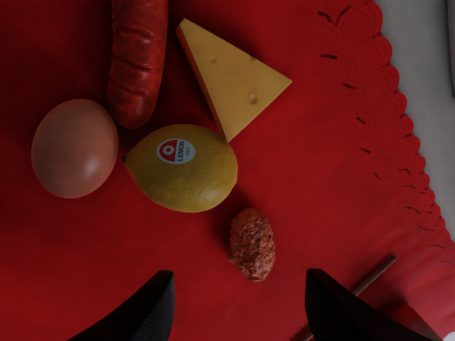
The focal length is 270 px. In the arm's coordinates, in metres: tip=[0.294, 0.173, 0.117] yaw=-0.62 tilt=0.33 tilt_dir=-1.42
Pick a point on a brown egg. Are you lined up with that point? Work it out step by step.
Brown egg: pixel (74, 141)
Spot straight below the gripper: (205, 186)
Gap right in the image ≈ -0.070 m
Gap up in the image ≈ 0.056 m
Image right, in the arm's axes = (cos(yaw), sin(yaw)) = (cos(-0.62), sin(-0.62)) = (0.814, -0.581)
Image up, in the arm's axes = (-sin(yaw), cos(yaw)) = (0.581, 0.814)
Move = gap right · image right + gap up · image up = -0.070 · (0.814, -0.581) + 0.056 · (0.581, 0.814) = (-0.024, 0.086) m
Target = tip + move = (0.294, 0.173) + (-0.024, 0.086) = (0.270, 0.259) m
Length of the move = √((-0.024)² + 0.086²) = 0.089 m
Lined up (within 0.02 m)? 0.089 ≥ 0.02, so no
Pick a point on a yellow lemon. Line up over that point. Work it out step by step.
Yellow lemon: pixel (200, 178)
Spot straight below the gripper: (205, 186)
Gap right in the image ≈ -0.010 m
Gap up in the image ≈ 0.035 m
Image right, in the arm's axes = (cos(yaw), sin(yaw)) = (cos(-0.62), sin(-0.62)) = (0.814, -0.581)
Image up, in the arm's axes = (-sin(yaw), cos(yaw)) = (0.581, 0.814)
Move = gap right · image right + gap up · image up = -0.010 · (0.814, -0.581) + 0.035 · (0.581, 0.814) = (0.012, 0.034) m
Target = tip + move = (0.294, 0.173) + (0.012, 0.034) = (0.306, 0.207) m
Length of the move = √(0.012² + 0.034²) = 0.036 m
Lined up already (within 0.02 m)? 0.036 ≥ 0.02, so no
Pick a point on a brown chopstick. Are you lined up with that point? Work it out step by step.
Brown chopstick: pixel (379, 270)
Spot straight below the gripper: (205, 186)
Gap right in the image ≈ 0.184 m
Gap up in the image ≈ -0.125 m
Image right, in the arm's axes = (cos(yaw), sin(yaw)) = (cos(-0.62), sin(-0.62)) = (0.814, -0.581)
Image up, in the arm's axes = (-sin(yaw), cos(yaw)) = (0.581, 0.814)
Move = gap right · image right + gap up · image up = 0.184 · (0.814, -0.581) + (-0.125) · (0.581, 0.814) = (0.077, -0.209) m
Target = tip + move = (0.294, 0.173) + (0.077, -0.209) = (0.371, -0.036) m
Length of the move = √(0.077² + (-0.209)²) = 0.223 m
Lined up (within 0.02 m)? 0.223 ≥ 0.02, so no
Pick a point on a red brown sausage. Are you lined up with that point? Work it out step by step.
Red brown sausage: pixel (131, 23)
Spot straight below the gripper: (205, 186)
Gap right in the image ≈ -0.036 m
Gap up in the image ≈ 0.108 m
Image right, in the arm's axes = (cos(yaw), sin(yaw)) = (cos(-0.62), sin(-0.62)) = (0.814, -0.581)
Image up, in the arm's axes = (-sin(yaw), cos(yaw)) = (0.581, 0.814)
Move = gap right · image right + gap up · image up = -0.036 · (0.814, -0.581) + 0.108 · (0.581, 0.814) = (0.033, 0.109) m
Target = tip + move = (0.294, 0.173) + (0.033, 0.109) = (0.327, 0.282) m
Length of the move = √(0.033² + 0.109²) = 0.114 m
Lined up (within 0.02 m)? 0.114 ≥ 0.02, so no
